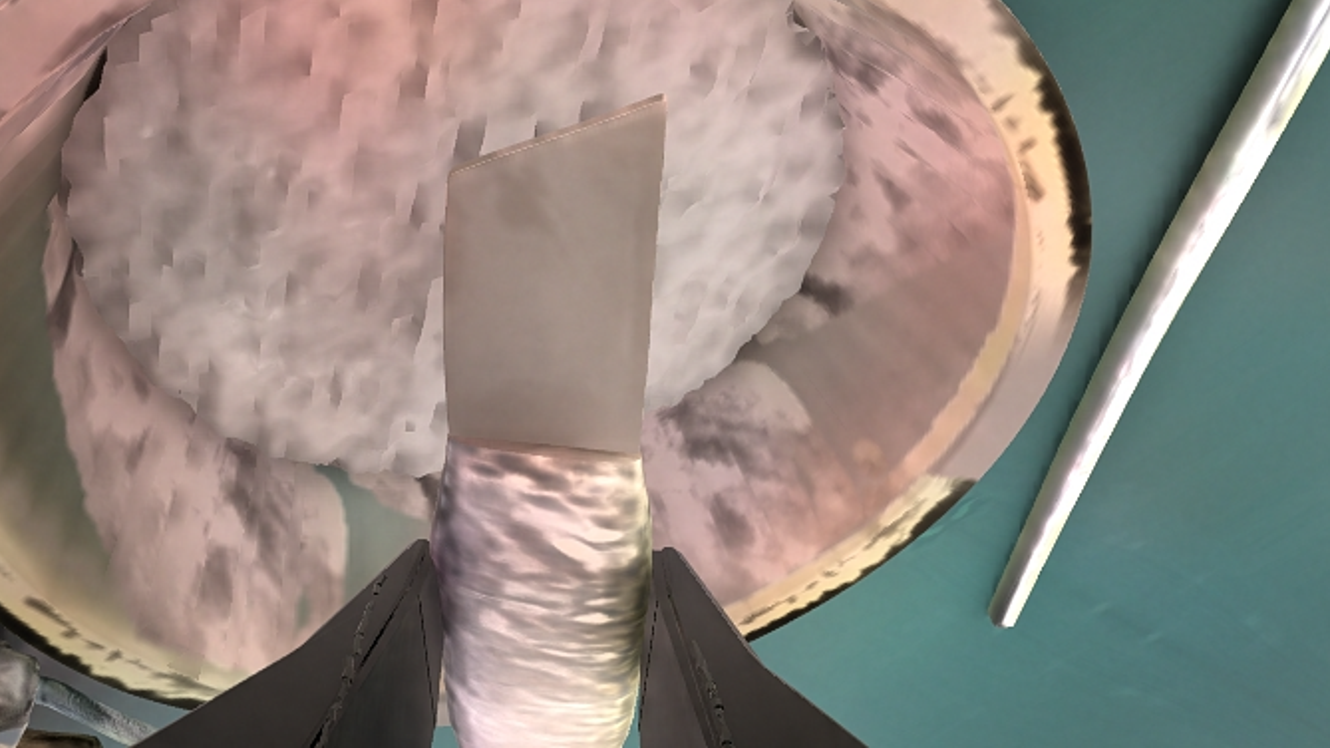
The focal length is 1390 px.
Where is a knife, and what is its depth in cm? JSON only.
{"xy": [545, 671], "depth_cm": 14.6}
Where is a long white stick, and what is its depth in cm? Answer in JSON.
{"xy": [1114, 373], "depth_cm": 23.8}
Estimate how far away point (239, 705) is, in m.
0.094
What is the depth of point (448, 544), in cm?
13.2
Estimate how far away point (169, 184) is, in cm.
16.5
